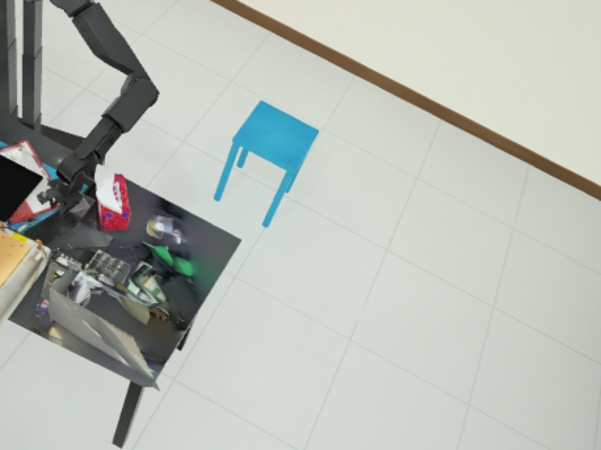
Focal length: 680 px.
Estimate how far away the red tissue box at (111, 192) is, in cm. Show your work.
Physical span ≈ 21.2 cm
Edge pixels: (108, 168), (117, 229)
Span in pixels = √((117 − 108)² + (229 − 168)²) = 62 px
Distance = focal length × physical span / span in pixels = 680 × 21.2 / 62 = 232.5 cm
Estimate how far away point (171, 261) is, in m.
2.229
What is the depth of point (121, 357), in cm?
199.7
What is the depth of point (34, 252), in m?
2.071
